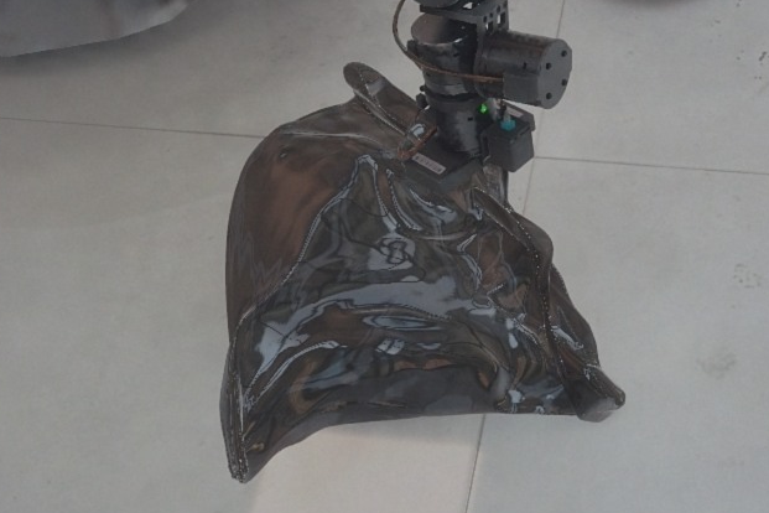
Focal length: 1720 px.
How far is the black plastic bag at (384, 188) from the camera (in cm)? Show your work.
Actual size ≈ 32.2 cm
Edge pixels: (363, 63), (424, 416)
Size in pixels = √((424 − 363)² + (416 − 63)²) = 358 px
Depth = focal length × actual size ÷ size in pixels = 1720 × 32.2 ÷ 358 = 154.7 cm
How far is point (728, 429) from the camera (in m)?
1.52
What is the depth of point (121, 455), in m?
1.53
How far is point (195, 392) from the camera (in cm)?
157.3
